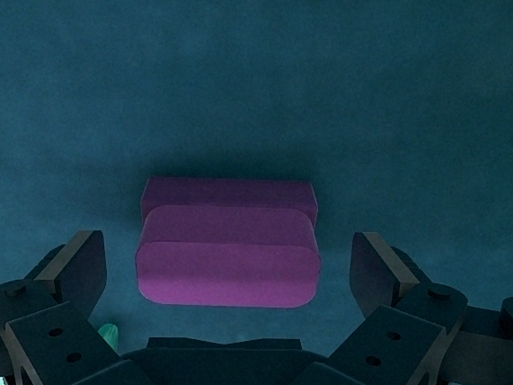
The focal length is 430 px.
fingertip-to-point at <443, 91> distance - 93 millimetres
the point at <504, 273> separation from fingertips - 133 millimetres
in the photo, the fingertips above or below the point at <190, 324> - above
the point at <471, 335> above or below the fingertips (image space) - below
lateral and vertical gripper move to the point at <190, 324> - left 19 millimetres, down 62 millimetres
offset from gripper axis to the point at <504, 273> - right 125 millimetres, down 27 millimetres
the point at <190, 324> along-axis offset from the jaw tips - 45 millimetres
